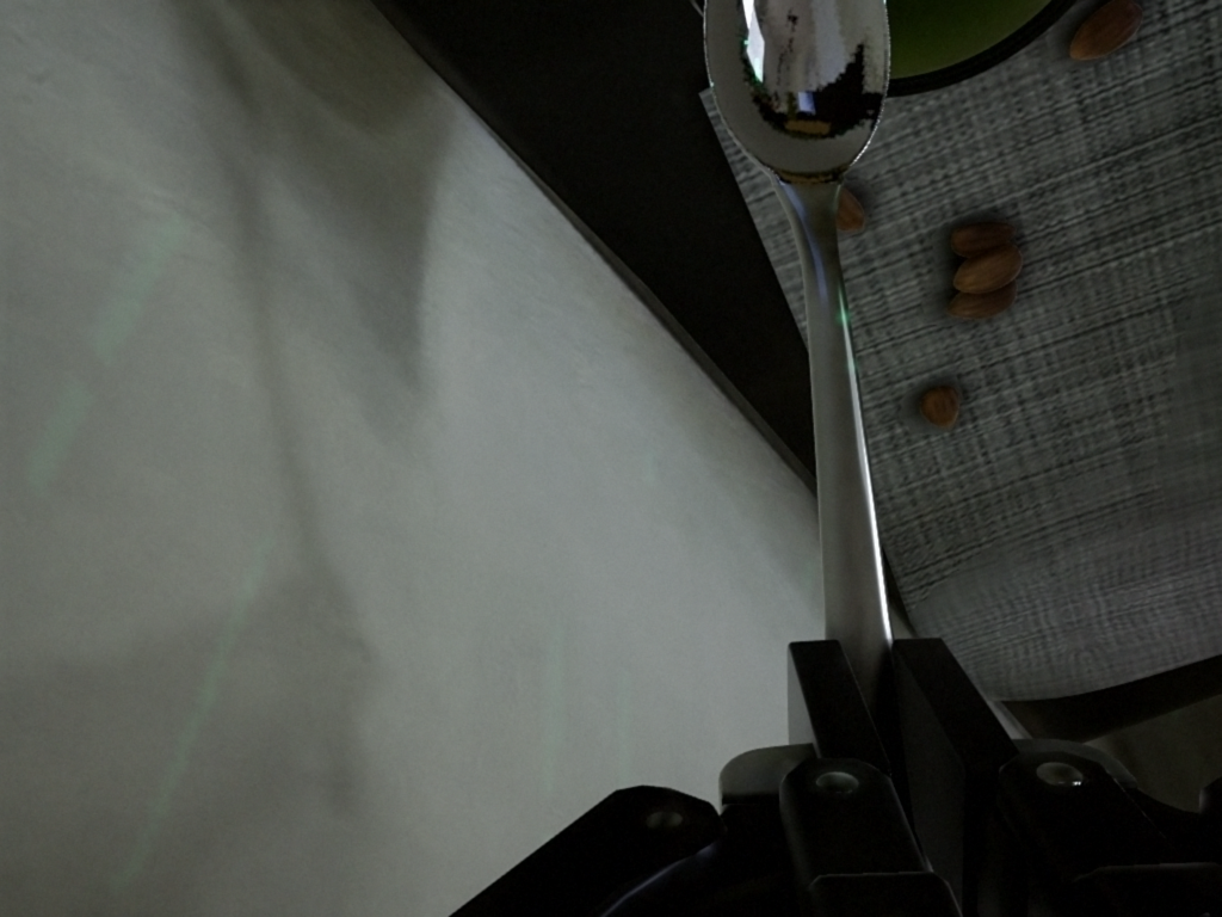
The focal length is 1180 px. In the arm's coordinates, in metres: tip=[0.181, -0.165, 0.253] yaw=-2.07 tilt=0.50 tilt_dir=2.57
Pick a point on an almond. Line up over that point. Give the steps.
Almond: at (971, 277)
Where the gripper would land: (756, 25)
Error right in the image: about 0.072 m
Error up in the image: about -0.080 m
Image right, in the arm's axes = (cos(yaw), sin(yaw)) = (cos(-2.07), sin(-2.07)) = (-0.479, -0.878)
Image up, in the arm's axes = (-sin(yaw), cos(yaw)) = (0.878, -0.479)
Move = error right * image right + error up * image up = 0.072 * (-0.479, -0.878) + (-0.080) * (0.878, -0.479) = (-0.105, -0.025) m
New position = tip + move = (0.181, -0.165) + (-0.105, -0.025) = (0.076, -0.190) m
Distance to move = sqrt((-0.105)^2 + (-0.025)^2) = 0.108 m
Lined up to begin with (within 0.02 m)? 0.108 >= 0.02, so no
